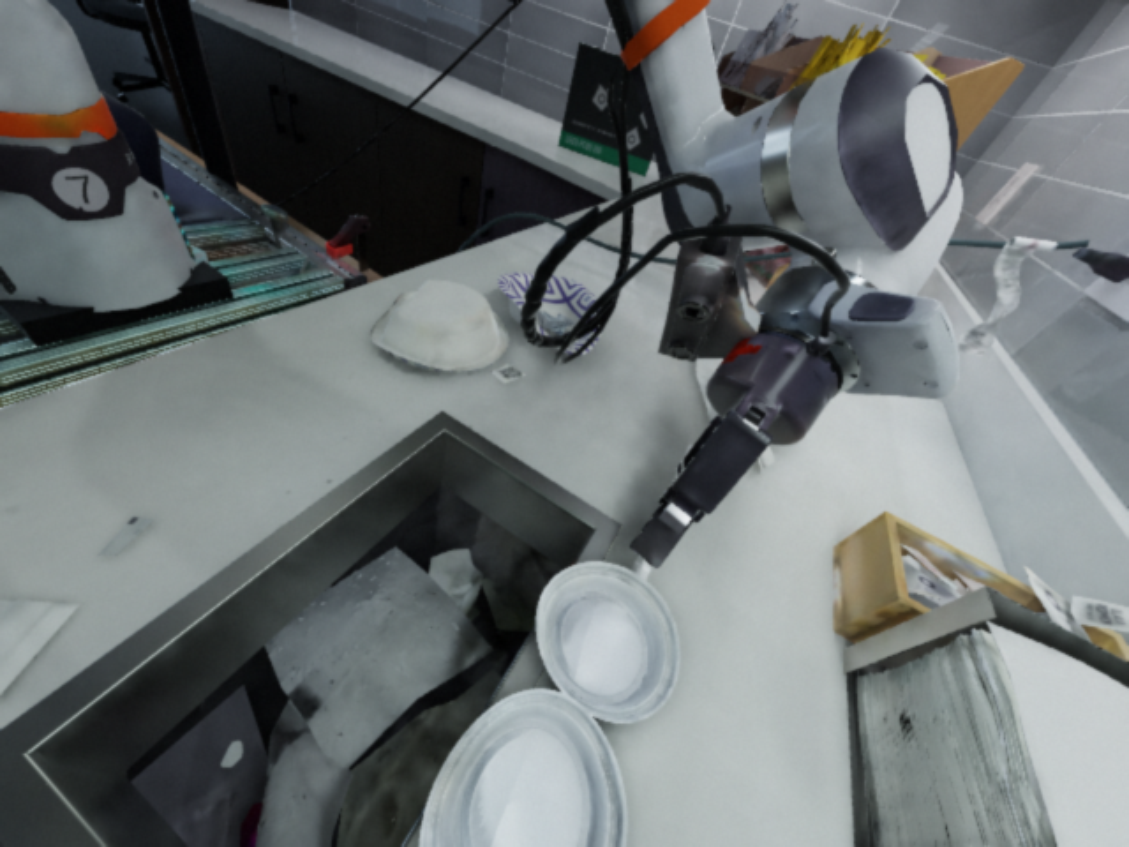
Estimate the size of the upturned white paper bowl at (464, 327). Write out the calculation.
Actual span ≈ 14.2 cm
Opposite edges: (393, 303), (500, 356)
Apparent span = √((500 - 393)² + (356 - 303)²) = 119 px
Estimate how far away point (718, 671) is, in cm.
26.8
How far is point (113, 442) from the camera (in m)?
0.273
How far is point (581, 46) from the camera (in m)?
1.142
